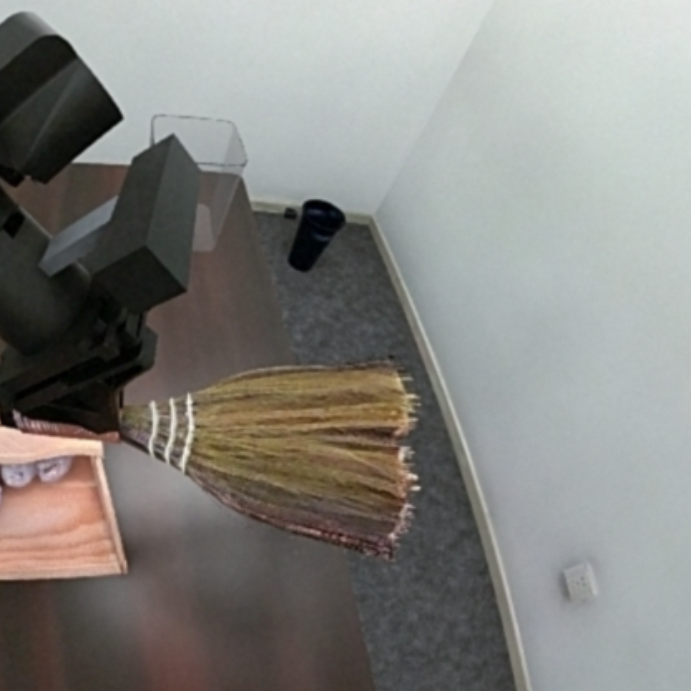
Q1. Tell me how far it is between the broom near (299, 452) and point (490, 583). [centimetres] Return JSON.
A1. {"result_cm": 137.0}

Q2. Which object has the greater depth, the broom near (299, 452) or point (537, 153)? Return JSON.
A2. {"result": "point (537, 153)"}

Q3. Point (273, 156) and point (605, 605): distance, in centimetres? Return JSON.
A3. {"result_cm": 181.0}

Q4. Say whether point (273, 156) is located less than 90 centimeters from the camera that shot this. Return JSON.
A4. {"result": false}

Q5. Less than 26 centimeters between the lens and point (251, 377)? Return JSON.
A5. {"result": false}

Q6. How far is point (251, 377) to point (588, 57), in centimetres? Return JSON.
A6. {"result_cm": 131.8}

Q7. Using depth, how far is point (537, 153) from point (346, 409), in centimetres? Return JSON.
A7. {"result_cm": 125.1}

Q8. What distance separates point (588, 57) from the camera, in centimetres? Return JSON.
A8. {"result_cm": 104.7}

